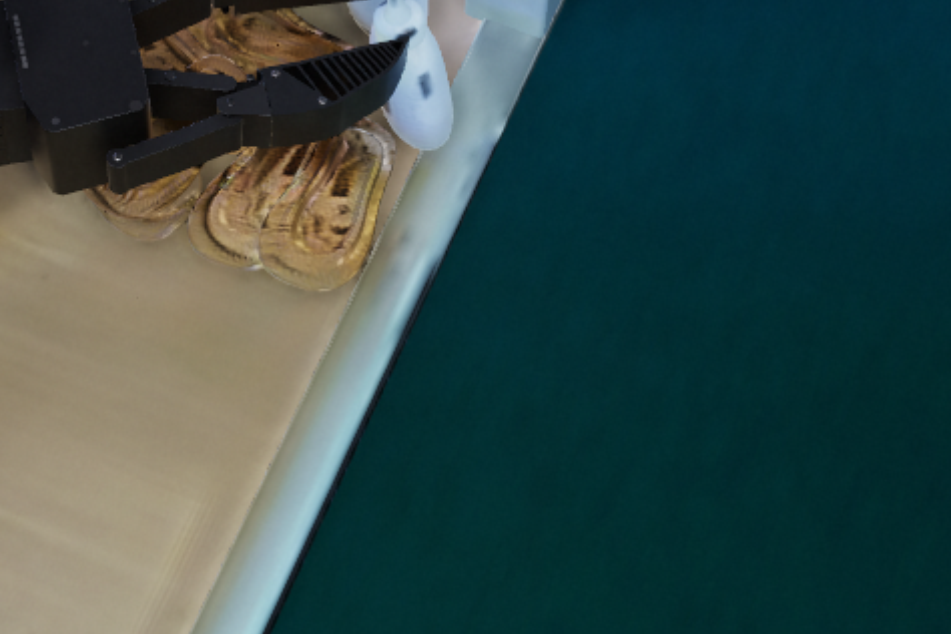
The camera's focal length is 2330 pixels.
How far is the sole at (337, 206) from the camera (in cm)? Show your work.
True span ≈ 3.9 cm
Edges: (293, 184), (374, 225)
Span in pixels = sqrt((374 - 293)^2 + (225 - 184)^2) = 91 px
Depth = focal length * true span / span in pixels = 2330 * 3.9 / 91 = 99.9 cm
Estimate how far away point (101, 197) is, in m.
0.98
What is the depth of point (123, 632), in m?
0.91
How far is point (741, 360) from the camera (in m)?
0.99
